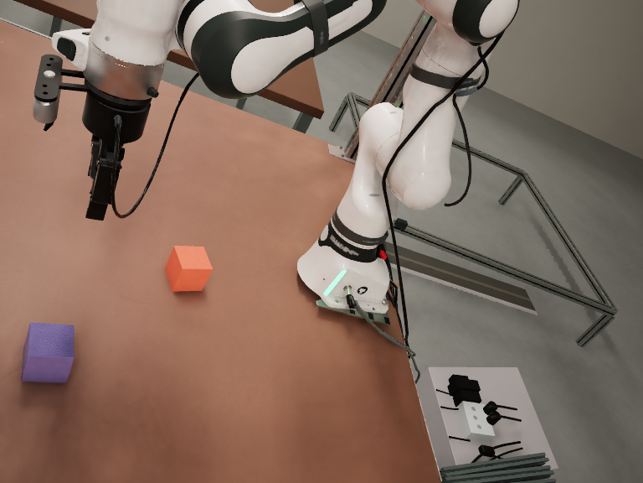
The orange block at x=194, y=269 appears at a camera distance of 109.4 cm.
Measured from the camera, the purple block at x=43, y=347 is 83.7 cm away.
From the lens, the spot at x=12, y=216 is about 107.5 cm away.
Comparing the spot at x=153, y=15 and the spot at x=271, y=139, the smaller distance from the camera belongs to the spot at x=153, y=15.
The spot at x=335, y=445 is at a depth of 101.4 cm.
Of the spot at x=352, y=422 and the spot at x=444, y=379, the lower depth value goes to the spot at x=352, y=422.
